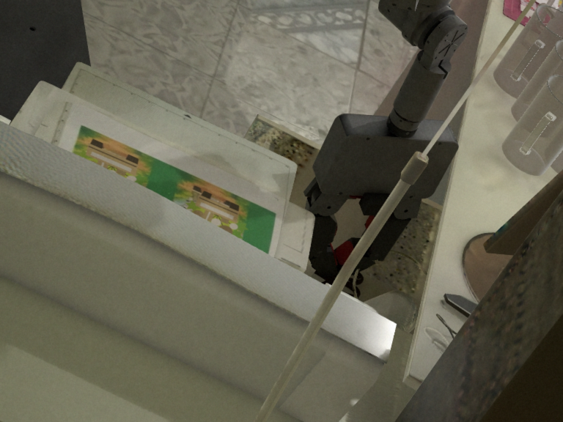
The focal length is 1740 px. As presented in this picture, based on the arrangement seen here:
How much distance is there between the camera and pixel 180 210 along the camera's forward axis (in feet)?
6.537

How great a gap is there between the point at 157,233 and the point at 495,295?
384 millimetres

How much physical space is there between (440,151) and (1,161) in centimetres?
69.9

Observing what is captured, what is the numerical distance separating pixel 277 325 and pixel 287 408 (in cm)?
12.3

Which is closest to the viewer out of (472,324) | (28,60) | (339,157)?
(472,324)

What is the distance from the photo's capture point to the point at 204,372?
2.035 m

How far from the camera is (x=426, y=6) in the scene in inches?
85.99

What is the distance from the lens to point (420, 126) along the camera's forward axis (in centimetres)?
237.4

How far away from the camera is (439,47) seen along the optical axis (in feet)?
7.320

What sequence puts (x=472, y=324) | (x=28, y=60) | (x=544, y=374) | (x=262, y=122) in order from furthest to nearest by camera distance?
(x=28, y=60), (x=262, y=122), (x=472, y=324), (x=544, y=374)

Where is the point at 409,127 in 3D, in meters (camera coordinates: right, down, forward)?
(0.171, -0.112, 2.330)

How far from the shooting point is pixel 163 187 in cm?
219.2

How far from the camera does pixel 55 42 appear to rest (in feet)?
9.250

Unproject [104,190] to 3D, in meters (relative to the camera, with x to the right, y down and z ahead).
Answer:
(-0.199, -0.024, 1.959)

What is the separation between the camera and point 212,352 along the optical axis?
2.016 meters

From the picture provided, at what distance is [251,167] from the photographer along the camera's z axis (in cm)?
233.3

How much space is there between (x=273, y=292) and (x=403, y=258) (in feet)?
2.087

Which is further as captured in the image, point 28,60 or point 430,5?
point 28,60

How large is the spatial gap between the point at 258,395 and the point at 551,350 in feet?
1.448

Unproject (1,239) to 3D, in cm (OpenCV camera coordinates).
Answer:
(-31.6, 3.3, 196.2)

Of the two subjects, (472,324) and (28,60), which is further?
(28,60)

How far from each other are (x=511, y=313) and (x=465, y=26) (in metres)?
0.539

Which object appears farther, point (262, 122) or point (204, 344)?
point (262, 122)
